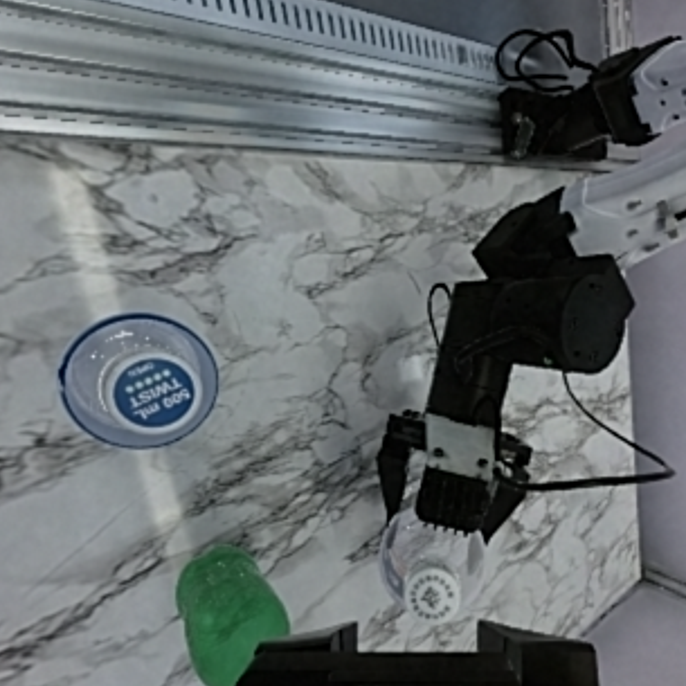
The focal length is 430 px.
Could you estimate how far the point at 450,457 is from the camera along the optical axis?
22.7 cm

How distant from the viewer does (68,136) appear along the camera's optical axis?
34.6cm

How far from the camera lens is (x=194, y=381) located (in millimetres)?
170

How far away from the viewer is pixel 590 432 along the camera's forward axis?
1.973 ft

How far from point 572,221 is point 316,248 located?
0.738 ft

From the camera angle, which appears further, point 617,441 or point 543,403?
point 617,441

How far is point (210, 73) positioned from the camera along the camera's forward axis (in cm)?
38.9

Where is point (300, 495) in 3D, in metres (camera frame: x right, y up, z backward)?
(-0.035, -0.147, -0.408)

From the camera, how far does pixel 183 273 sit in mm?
372

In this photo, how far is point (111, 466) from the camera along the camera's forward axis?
1.145 ft

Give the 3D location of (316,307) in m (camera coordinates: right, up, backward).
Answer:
(-0.018, 0.028, -0.417)

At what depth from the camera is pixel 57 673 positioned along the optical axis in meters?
0.33

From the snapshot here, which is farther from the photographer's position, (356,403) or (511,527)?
(511,527)

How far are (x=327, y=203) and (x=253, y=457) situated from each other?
0.784 feet

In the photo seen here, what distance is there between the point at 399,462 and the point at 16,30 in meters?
0.37

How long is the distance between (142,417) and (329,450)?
27.6 cm
